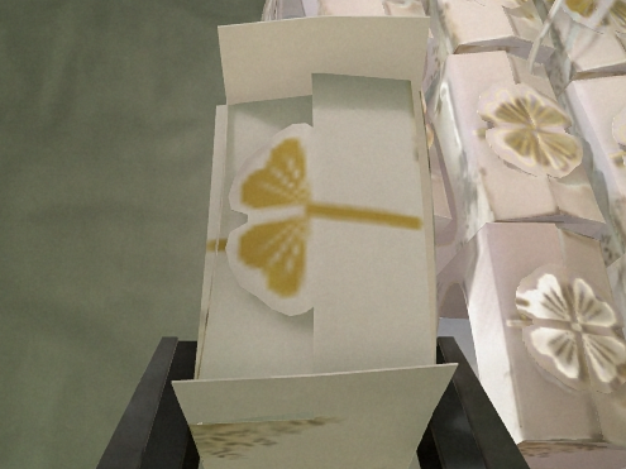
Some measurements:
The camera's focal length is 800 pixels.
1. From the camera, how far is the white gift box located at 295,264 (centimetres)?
17.4 centimeters
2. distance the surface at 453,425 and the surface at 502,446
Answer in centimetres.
1.2 centimeters
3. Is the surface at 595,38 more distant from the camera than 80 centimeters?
No
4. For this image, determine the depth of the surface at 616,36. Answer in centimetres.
38.5 centimeters
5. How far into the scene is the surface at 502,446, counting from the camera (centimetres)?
15.9 centimeters
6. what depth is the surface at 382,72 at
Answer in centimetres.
20.2 centimeters
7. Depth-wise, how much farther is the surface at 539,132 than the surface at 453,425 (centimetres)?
17.4 centimeters
